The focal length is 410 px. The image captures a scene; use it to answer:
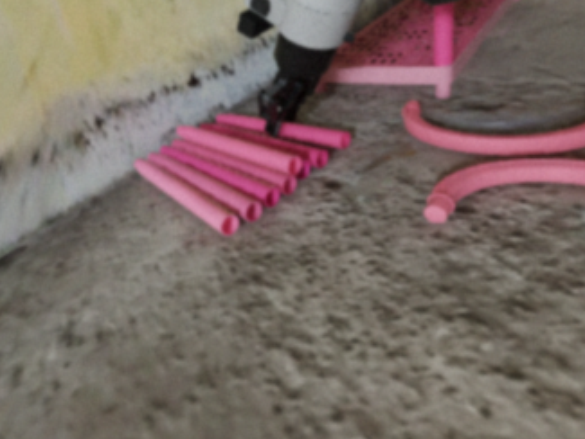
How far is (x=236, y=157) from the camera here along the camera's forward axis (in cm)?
55.6

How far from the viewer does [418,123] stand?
567 millimetres

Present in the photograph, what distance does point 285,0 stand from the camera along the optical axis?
44.2 centimetres

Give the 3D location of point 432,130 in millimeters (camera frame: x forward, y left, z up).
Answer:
(549, -163, 116)

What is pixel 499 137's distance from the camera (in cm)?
51.7

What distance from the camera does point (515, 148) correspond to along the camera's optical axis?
1.684 ft

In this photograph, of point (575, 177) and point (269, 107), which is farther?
point (269, 107)

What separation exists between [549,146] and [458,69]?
0.713ft

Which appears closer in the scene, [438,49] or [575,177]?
[575,177]

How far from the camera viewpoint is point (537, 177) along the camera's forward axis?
1.542 feet

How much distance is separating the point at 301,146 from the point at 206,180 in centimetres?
13.5

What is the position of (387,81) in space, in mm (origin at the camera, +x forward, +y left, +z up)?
(686, -145, 227)

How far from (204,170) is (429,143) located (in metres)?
0.287

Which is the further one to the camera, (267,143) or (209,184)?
(267,143)

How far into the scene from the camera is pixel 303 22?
1.447ft

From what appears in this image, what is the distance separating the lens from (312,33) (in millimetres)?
449

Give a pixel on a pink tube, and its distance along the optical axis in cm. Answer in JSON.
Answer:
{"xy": [319, 139], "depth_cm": 58.7}

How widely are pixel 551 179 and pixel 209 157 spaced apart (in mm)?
380
